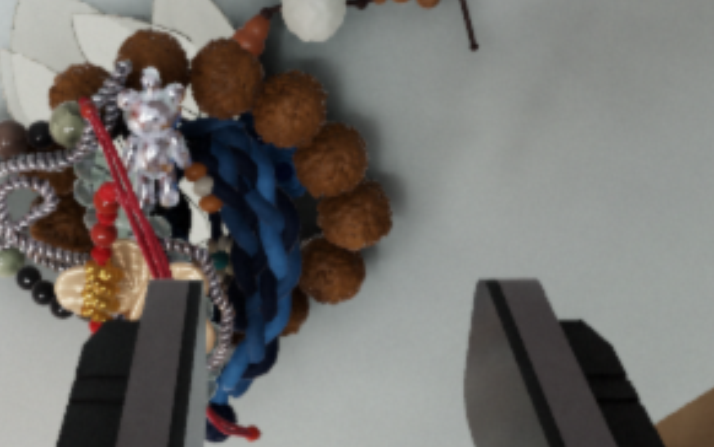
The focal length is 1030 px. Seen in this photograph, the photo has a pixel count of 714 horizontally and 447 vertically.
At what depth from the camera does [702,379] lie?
12.79 inches

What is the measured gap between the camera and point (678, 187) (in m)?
0.289

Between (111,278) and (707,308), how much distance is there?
0.575ft

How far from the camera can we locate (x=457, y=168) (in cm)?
28.1

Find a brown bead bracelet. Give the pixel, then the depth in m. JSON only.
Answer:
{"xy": [273, 104], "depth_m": 0.249}

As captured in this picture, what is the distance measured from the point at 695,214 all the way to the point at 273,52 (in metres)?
0.125

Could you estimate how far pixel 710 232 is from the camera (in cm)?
29.7

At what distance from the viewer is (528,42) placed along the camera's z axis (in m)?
0.264

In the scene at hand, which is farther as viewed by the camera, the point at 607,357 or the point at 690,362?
the point at 690,362

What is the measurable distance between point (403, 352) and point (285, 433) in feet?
0.154

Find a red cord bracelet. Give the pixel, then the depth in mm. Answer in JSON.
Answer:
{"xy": [158, 264], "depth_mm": 211}

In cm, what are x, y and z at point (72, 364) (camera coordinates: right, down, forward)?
(-8.5, 4.3, 30.5)

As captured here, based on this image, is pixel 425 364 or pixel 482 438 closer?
pixel 482 438

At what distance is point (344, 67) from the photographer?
0.264 meters

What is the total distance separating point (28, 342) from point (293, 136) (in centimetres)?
11.1

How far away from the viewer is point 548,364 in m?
0.114

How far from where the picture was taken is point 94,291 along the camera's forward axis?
23.7cm

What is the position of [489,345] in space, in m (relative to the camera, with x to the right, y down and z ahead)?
(0.016, 0.014, 0.126)

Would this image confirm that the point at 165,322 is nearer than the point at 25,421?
Yes
